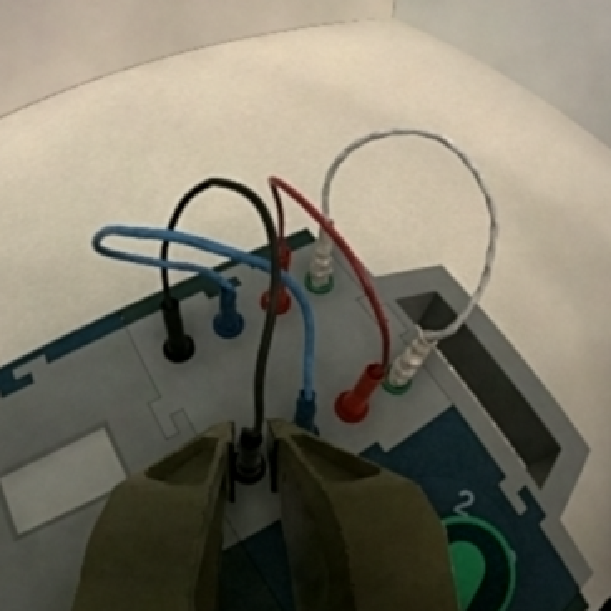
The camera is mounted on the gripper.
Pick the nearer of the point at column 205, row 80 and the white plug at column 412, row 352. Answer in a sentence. The white plug at column 412, row 352 is closer.
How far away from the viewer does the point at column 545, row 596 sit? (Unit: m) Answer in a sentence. Its depth is about 0.13 m.
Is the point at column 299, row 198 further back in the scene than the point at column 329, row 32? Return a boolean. false
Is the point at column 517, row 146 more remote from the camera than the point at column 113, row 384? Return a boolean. true
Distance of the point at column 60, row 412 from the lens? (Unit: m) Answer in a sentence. I'd estimate 0.15 m.
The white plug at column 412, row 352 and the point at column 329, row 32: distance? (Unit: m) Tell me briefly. Approximately 0.59 m.
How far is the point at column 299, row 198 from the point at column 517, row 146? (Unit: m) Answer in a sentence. That's roughly 0.45 m.
